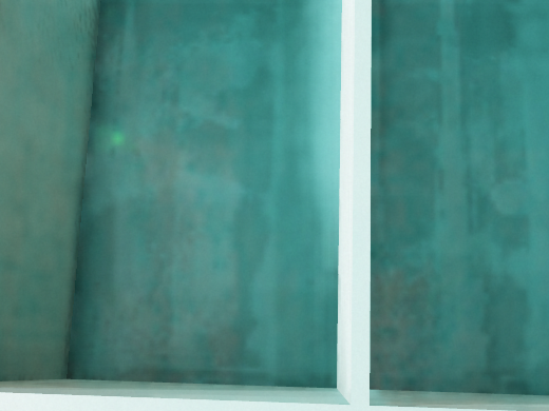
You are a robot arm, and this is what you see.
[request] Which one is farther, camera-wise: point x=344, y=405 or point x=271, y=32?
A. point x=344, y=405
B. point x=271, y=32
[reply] B. point x=271, y=32
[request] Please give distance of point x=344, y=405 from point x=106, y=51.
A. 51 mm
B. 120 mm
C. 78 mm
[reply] B. 120 mm
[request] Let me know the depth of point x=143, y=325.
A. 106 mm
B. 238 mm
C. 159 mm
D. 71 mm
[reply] C. 159 mm
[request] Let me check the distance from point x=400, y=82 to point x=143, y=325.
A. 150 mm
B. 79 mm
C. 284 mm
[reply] B. 79 mm
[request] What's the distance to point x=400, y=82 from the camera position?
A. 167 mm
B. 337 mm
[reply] A. 167 mm
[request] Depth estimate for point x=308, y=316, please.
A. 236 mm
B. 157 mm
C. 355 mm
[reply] B. 157 mm
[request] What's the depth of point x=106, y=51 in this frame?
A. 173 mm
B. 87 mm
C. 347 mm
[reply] A. 173 mm
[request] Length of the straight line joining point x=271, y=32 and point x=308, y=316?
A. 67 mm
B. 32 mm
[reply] A. 67 mm
